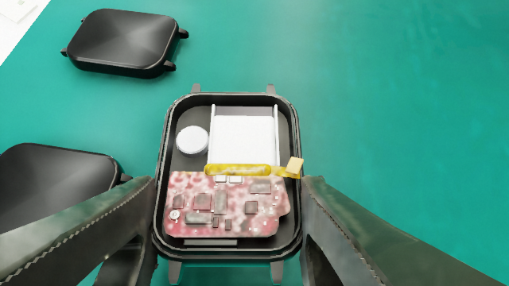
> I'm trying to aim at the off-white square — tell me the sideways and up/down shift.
left 4.9 in / up 1.3 in
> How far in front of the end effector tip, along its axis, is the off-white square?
4.9 in
